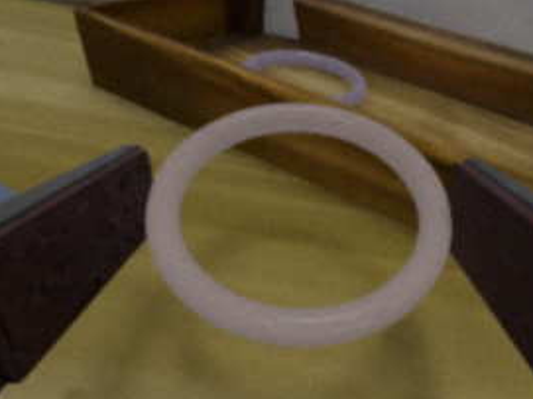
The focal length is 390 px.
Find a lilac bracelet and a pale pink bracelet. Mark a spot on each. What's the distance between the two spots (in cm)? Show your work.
Lilac bracelet: at (323, 63), depth ≈ 24.1 cm
Pale pink bracelet: at (191, 291), depth ≈ 7.5 cm
Offset in the image plane ≈ 12.8 cm
Depth offset = 24.1 - 7.5 = 16.6 cm
Distance = √(offset in the image plane² + depth offset²) = √(12.8² + 16.6²) = 21.0 cm
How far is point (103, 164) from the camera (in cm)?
7.6
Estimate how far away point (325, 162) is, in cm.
15.7
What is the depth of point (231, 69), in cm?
15.4
